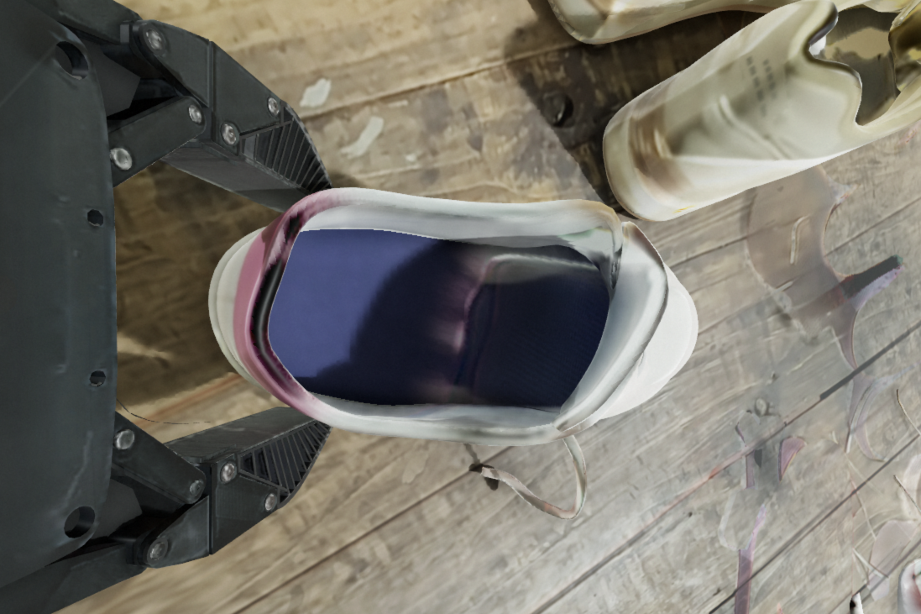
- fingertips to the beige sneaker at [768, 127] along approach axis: 4.4 cm.
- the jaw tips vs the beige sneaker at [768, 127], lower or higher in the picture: Lower.
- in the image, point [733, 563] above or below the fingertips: Below.
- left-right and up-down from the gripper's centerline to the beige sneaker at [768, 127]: 19.9 cm right / 8.7 cm up.
